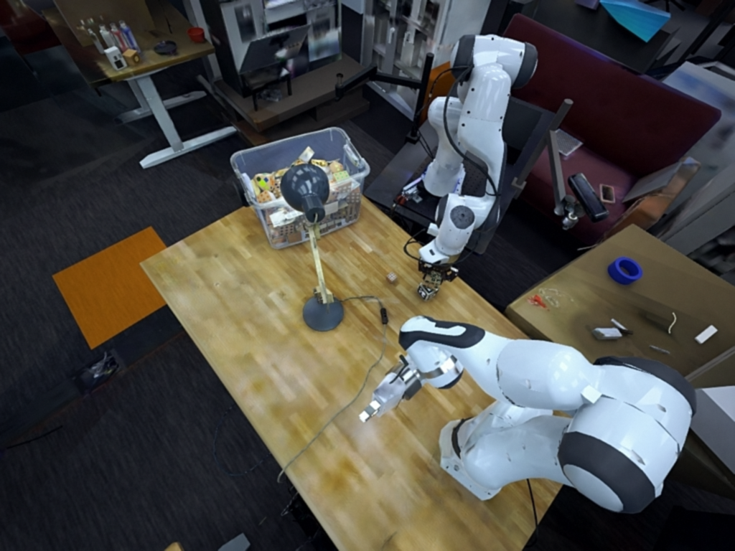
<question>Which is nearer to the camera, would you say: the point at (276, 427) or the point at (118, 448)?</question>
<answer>The point at (276, 427)</answer>
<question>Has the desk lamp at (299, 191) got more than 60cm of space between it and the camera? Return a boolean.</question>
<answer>True</answer>
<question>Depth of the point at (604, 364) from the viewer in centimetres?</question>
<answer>49cm</answer>
